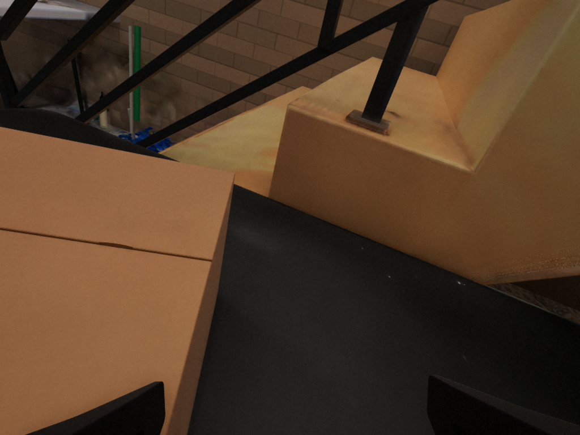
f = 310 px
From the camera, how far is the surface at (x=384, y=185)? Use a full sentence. The distance between the lens and the surface at (x=384, y=185) is 508 millimeters.
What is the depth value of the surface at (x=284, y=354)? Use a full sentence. The estimated depth of the surface at (x=284, y=354) from the camera is 346 millimeters.
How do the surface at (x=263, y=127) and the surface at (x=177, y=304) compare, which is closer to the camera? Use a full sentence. Of the surface at (x=263, y=127) and the surface at (x=177, y=304), the one in front from the camera's view is the surface at (x=177, y=304).
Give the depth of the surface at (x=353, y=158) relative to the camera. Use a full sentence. In camera coordinates, the surface at (x=353, y=158) has a depth of 503 millimeters.
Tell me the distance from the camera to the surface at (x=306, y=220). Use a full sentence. The camera sees the surface at (x=306, y=220) at a depth of 566 millimeters.
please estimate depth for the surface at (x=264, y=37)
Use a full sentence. The z-distance from the camera to the surface at (x=264, y=37) is 1572 millimeters.
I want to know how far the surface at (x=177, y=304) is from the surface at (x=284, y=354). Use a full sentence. The surface at (x=284, y=354) lies at a distance from the surface at (x=177, y=304) of about 219 millimeters.
